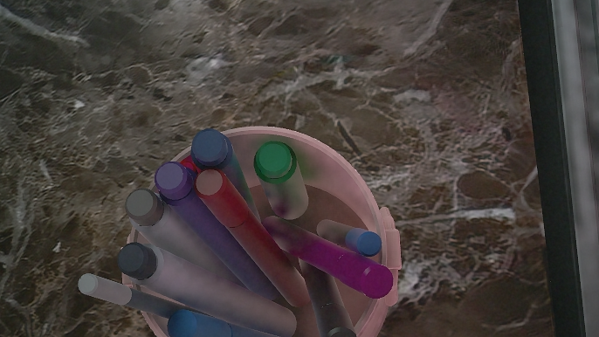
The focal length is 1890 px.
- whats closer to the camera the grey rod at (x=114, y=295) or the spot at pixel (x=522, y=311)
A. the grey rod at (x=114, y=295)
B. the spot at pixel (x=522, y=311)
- A. the grey rod at (x=114, y=295)
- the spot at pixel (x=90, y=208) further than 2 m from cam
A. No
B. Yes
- A. No
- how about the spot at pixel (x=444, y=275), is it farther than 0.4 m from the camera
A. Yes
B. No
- A. Yes
